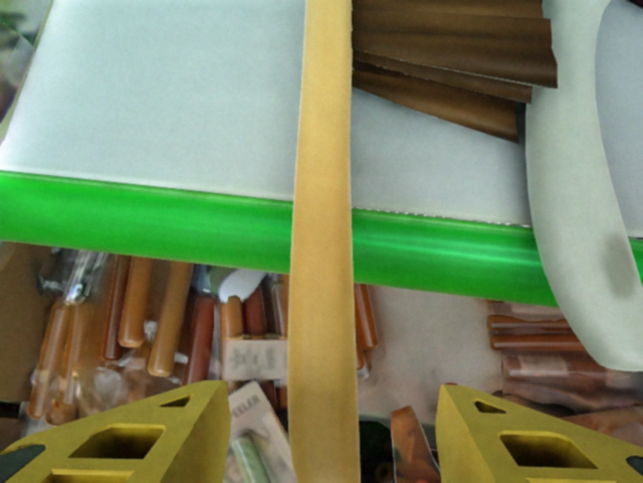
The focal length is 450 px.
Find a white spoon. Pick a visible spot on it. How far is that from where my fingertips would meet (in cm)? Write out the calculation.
Where the fingertips would meet: at (332, 397), depth ≈ 9.4 cm
White spoon: at (238, 280), depth ≈ 45.8 cm
Forward = object depth − fingertip depth = 45.8 − 9.4 = 36.4 cm
Right of the fingertips ≈ -8.8 cm
Down from the fingertips ≈ 0.7 cm
Distance = √(forward² + right² + down²) = √(36.4² + (-8.8)² + 0.7²) = 37.5 cm
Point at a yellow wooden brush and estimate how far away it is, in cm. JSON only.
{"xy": [413, 40], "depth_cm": 14.5}
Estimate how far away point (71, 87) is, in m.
0.18
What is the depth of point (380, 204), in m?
0.16
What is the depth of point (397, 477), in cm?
40.5
